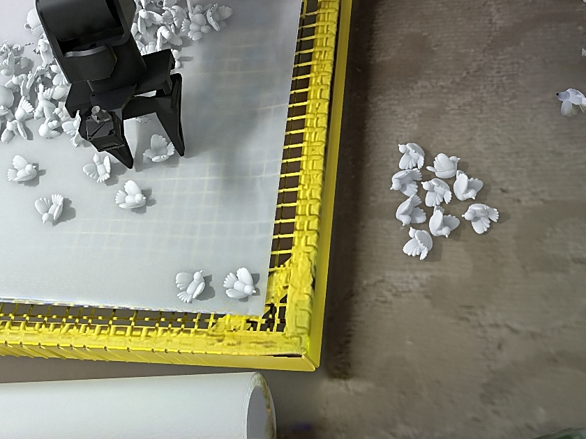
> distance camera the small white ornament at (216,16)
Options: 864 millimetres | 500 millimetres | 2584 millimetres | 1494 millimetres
864 millimetres
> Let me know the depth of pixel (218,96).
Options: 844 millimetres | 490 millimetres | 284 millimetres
844 millimetres
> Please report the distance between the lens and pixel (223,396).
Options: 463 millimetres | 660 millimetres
660 millimetres
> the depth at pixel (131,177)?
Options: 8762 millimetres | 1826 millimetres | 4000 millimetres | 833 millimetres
833 millimetres
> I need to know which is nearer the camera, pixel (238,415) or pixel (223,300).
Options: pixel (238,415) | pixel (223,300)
pixel (238,415)
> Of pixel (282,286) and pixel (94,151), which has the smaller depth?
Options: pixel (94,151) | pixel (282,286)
pixel (282,286)
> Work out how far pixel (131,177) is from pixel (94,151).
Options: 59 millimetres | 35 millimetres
59 millimetres
